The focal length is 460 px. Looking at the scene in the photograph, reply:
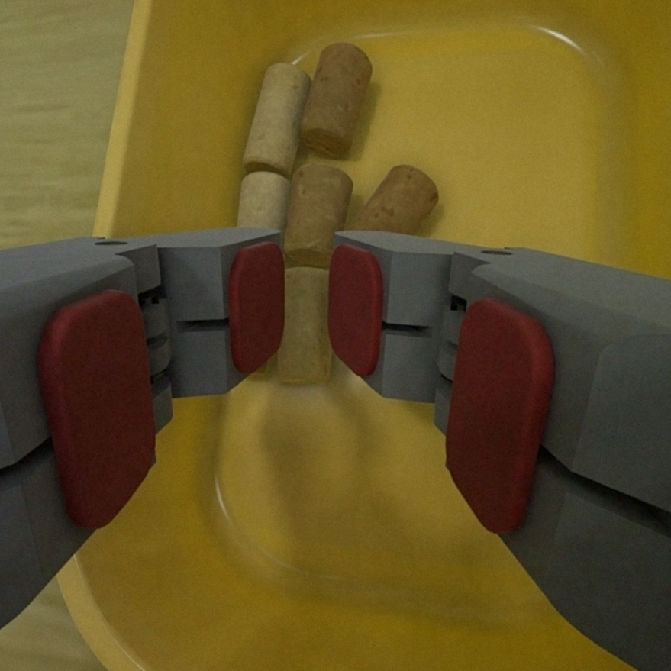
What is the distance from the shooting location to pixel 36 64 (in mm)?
232

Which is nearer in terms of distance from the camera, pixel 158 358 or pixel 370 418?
pixel 158 358

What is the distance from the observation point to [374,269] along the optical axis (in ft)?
0.341

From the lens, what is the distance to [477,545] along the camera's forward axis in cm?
15.0

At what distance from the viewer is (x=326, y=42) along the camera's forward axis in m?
0.199

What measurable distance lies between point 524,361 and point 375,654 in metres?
0.107

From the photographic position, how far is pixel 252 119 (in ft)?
0.644

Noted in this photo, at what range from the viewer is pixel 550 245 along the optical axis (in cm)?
16.7

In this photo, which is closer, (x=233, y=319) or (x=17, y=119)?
(x=233, y=319)

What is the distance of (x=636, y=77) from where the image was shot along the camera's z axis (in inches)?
6.47

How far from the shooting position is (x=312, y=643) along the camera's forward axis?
12.4 cm

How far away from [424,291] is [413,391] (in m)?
0.023

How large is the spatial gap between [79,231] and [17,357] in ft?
0.609

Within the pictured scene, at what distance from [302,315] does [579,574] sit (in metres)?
0.116

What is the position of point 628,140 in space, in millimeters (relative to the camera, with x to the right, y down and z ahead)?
(100, -66, 165)

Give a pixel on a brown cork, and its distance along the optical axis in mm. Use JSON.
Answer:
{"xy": [335, 65], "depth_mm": 173}

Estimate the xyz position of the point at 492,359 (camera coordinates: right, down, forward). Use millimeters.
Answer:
(21, 3, 62)

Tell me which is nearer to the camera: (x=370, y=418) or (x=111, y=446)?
(x=111, y=446)
